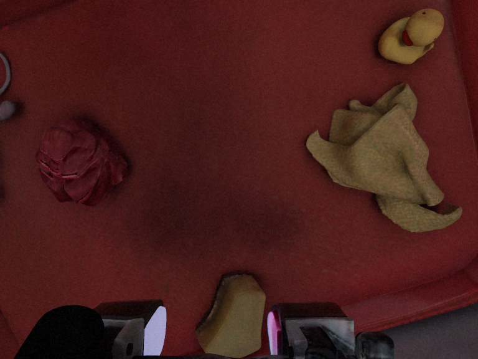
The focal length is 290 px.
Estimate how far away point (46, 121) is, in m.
0.203
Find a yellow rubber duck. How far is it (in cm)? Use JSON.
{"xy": [401, 49], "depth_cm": 17.8}
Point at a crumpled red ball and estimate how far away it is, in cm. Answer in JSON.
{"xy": [90, 153], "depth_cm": 17.7}
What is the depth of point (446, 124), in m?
0.202
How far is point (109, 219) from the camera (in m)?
0.216
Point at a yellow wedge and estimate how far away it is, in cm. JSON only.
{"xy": [226, 336], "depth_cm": 20.4}
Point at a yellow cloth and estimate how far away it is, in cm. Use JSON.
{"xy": [379, 133], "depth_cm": 16.8}
